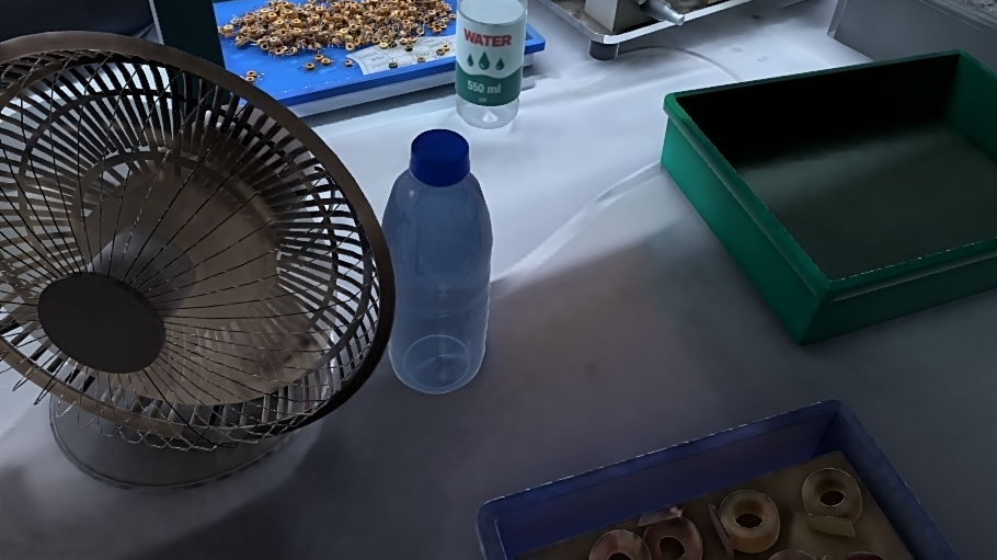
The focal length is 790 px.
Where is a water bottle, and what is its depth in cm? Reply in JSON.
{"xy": [480, 84], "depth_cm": 76.1}
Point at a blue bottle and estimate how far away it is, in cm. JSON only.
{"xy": [451, 201], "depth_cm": 45.7}
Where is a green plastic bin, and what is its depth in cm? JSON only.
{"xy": [850, 242], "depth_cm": 71.9}
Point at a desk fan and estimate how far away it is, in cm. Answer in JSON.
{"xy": [175, 255], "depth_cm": 40.6}
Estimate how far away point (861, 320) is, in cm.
63.2
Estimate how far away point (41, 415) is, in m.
0.517
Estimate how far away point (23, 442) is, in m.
0.503
